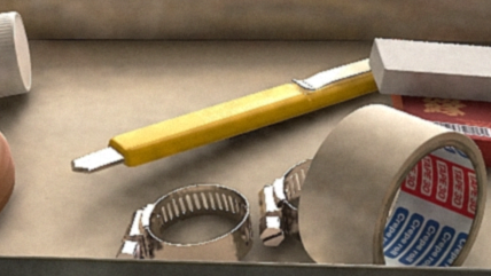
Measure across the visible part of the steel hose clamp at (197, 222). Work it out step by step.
Real size ≈ 4.1 cm
Edge pixels: (128, 222), (251, 222)
Size in pixels = 251 - 128 = 123 px
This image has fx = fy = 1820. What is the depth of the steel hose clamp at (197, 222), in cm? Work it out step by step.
Depth = focal length · real size / size in pixels = 1820 · 4.1 / 123 = 60.7 cm
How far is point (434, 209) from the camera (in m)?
0.57
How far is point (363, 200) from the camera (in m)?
0.53
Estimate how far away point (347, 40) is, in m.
0.72
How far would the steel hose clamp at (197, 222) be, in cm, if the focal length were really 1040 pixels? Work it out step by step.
Depth = focal length · real size / size in pixels = 1040 · 4.1 / 123 = 34.7 cm
